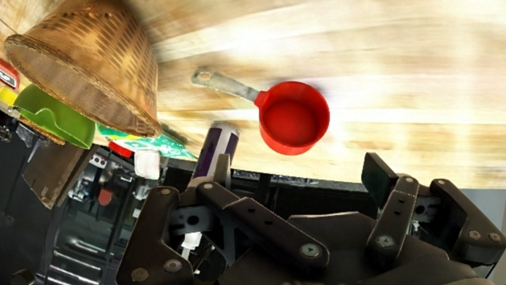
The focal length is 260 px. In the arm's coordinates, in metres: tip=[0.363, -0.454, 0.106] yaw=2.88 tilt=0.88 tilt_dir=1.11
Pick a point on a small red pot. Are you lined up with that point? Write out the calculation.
Small red pot: at (304, 119)
Where the gripper would land if it went straight down: (313, 64)
Gap right in the picture: about 0.008 m (measured in the arm's xy plane; from this camera angle, the point appears left of the landing spot)
Gap up in the picture: about -0.061 m
Picture right, in the arm's axes = (cos(yaw), sin(yaw)) = (cos(2.88), sin(2.88)) = (-0.966, 0.259)
Picture up, in the arm's axes = (-sin(yaw), cos(yaw)) = (-0.259, -0.966)
Move = gap right * picture right + gap up * picture up = 0.008 * (-0.966, 0.259) + (-0.061) * (-0.259, -0.966) = (0.008, 0.061) m
New position = tip + move = (0.363, -0.454) + (0.008, 0.061) = (0.371, -0.393) m
Length of the move = sqrt(0.008^2 + 0.061^2) = 0.062 m
Lined up (within 0.02 m)? 0.062 >= 0.02, so no
